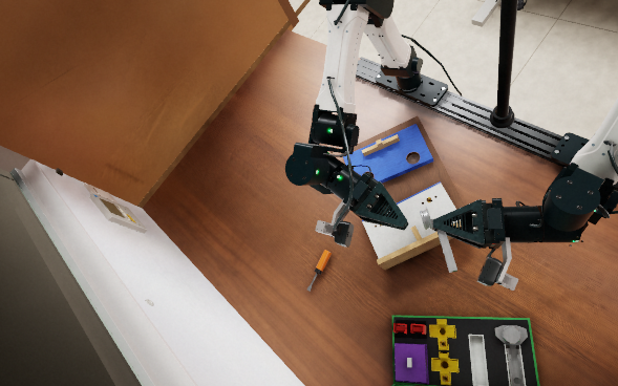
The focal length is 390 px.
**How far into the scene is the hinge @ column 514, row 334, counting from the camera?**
About 73.6 centimeters.

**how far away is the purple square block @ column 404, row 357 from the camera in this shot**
Somewhere near 80.4 centimeters.

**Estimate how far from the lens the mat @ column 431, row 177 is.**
95.0 centimeters from the camera.

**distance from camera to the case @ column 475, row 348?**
Close to 77.9 centimeters.

